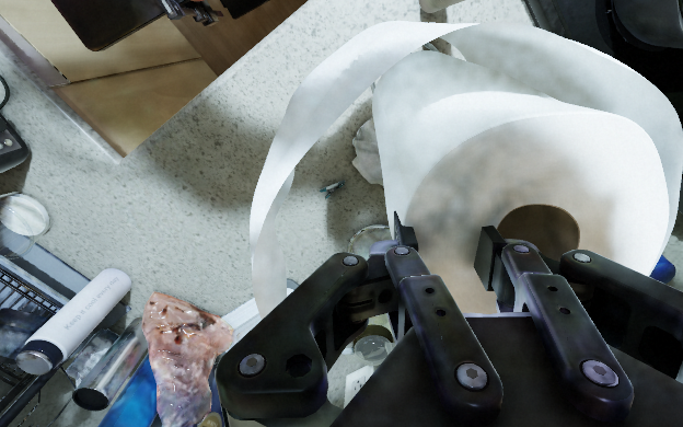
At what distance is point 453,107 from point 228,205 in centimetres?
66.4

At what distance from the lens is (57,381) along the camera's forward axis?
1036 millimetres

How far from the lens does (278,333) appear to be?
0.294 ft

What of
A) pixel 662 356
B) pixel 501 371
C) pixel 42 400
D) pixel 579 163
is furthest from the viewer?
pixel 42 400

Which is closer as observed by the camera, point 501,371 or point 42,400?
point 501,371

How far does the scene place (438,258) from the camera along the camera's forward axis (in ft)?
0.501

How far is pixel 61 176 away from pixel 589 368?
36.30 inches

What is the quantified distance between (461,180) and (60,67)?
3.091ft

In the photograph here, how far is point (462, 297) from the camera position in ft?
0.541

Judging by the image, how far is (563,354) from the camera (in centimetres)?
7.3

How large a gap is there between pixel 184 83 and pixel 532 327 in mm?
1254

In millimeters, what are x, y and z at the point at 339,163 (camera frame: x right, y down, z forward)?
(2, -102, 688)

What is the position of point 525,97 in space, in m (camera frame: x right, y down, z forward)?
(0.083, -0.052, 0.144)

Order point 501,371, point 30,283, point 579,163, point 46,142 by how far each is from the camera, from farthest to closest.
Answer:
1. point 30,283
2. point 46,142
3. point 579,163
4. point 501,371

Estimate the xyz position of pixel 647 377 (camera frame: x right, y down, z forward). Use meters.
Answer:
(0.067, 0.035, 0.073)

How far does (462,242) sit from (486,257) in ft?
0.041

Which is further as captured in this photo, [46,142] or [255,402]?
[46,142]

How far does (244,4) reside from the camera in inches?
49.06

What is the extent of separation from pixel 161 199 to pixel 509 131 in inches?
30.38

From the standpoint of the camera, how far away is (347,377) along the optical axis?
75.6 cm

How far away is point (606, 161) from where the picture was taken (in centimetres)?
12.8

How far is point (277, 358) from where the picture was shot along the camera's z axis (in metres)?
0.083

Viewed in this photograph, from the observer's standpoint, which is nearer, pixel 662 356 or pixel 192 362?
pixel 662 356
